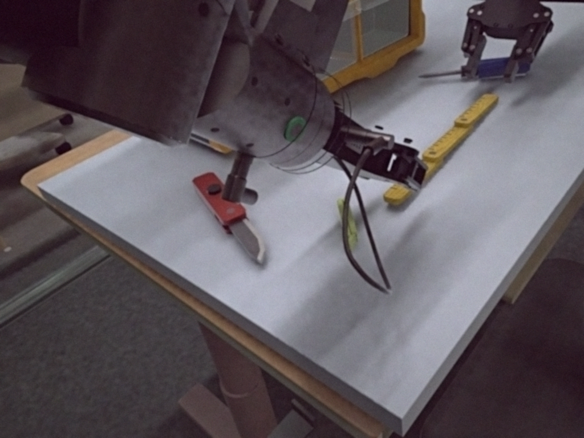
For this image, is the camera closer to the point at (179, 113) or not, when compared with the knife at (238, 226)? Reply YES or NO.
YES

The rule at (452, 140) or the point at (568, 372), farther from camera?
the point at (568, 372)

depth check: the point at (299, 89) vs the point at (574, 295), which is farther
the point at (574, 295)

